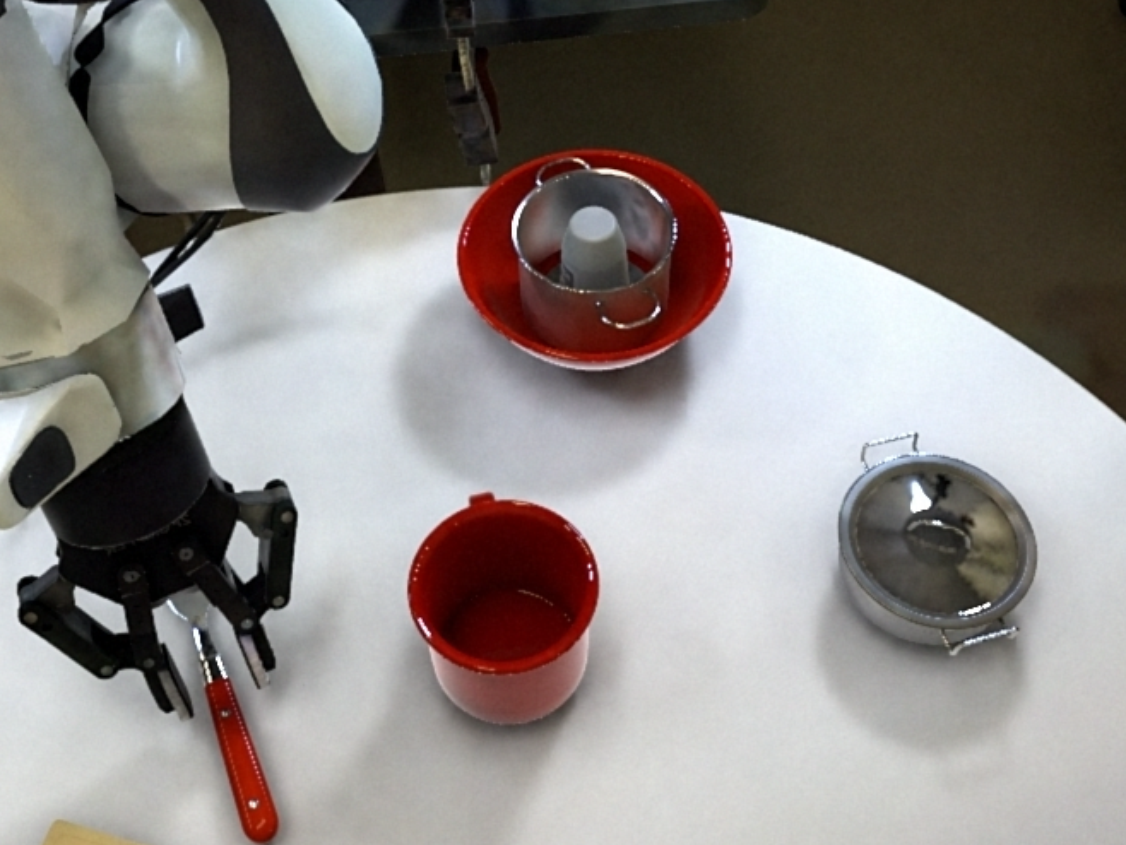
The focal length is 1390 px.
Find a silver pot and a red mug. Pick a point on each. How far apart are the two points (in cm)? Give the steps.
Silver pot: at (642, 308), depth ~ 80.5 cm
Red mug: at (495, 563), depth ~ 72.7 cm
Offset across the image ~ 15.8 cm
Depth offset = 80.5 - 72.7 = 7.8 cm
Total distance = sqrt(offset across the image**2 + depth offset**2) = sqrt(15.8**2 + 7.8**2) = 17.6 cm
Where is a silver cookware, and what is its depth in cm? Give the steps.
Position in the image: (923, 522)
Edge pixels: (845, 496), (1030, 588)
Span in the image = sqrt((1030 - 845)**2 + (588 - 496)**2) = 207 px
Real span ~ 10.2 cm
Depth = focal length * real span / span in the image = 1390 * 10.2 / 207 = 68.5 cm
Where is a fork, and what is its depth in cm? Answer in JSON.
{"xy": [223, 703], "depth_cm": 70.3}
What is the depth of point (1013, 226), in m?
1.86
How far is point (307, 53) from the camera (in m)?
0.56
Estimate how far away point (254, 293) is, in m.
0.87
